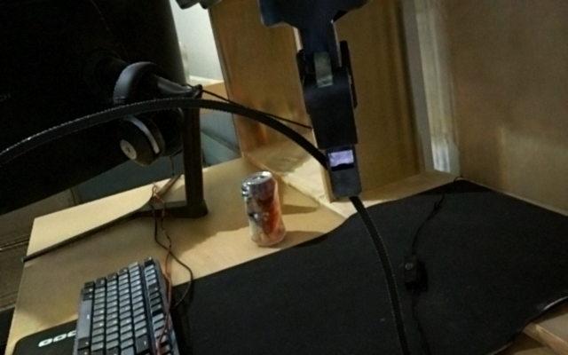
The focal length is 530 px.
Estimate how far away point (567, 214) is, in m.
0.784
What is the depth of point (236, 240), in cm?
98.9
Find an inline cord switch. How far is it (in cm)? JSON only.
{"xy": [411, 261], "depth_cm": 72.0}
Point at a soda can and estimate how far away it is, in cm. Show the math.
Position in the image: (262, 219)
Edge pixels: (255, 173), (271, 244)
Apparent size = √((271 - 255)² + (244 - 173)²) = 73 px
Real size ≈ 13.0 cm
Depth = focal length · real size / apparent size = 530 · 13.0 / 73 = 94.4 cm
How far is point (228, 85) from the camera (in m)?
1.511
